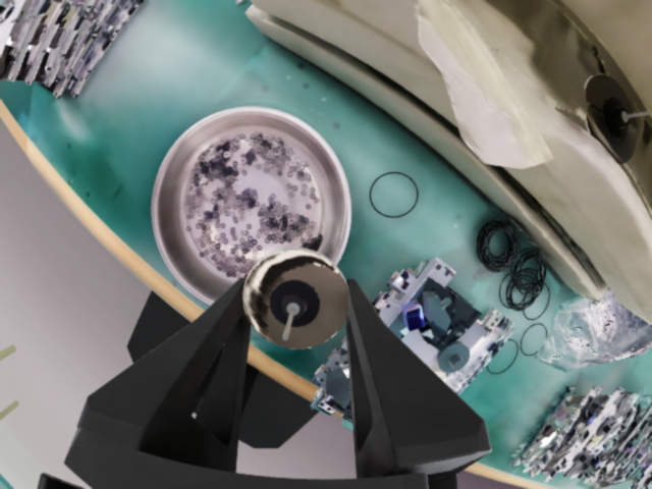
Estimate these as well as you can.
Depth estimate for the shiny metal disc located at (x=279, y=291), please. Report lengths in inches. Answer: 4.0
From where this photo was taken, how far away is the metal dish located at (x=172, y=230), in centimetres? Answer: 18.8
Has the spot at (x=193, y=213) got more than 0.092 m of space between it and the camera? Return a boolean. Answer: true
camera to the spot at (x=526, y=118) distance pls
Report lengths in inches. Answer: 2.7
